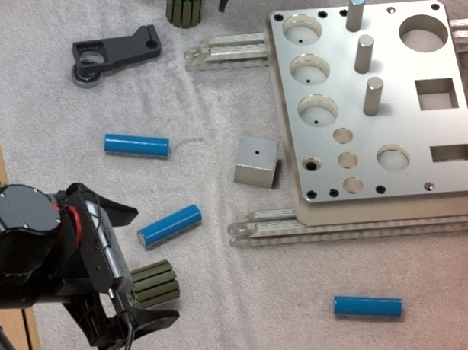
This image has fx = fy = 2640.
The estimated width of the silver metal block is 0.04 metres.
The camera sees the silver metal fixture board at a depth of 2.62 metres.
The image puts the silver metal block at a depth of 2.63 metres.
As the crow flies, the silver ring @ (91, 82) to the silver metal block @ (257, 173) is 0.21 metres.
